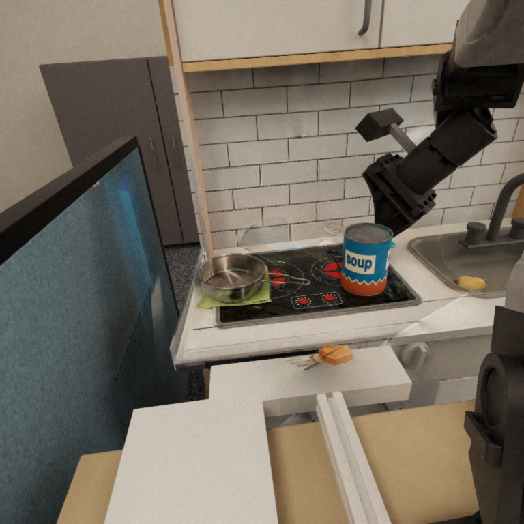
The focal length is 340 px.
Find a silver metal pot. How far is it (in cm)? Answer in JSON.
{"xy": [242, 268], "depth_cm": 54.0}
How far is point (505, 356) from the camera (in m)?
0.14
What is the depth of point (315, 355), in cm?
29.7
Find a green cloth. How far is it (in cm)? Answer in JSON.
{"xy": [211, 303], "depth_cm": 47.0}
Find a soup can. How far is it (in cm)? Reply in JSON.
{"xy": [369, 257], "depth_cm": 43.6}
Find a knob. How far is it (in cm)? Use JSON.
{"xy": [414, 356], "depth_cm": 40.8}
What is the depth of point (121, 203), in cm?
58.9
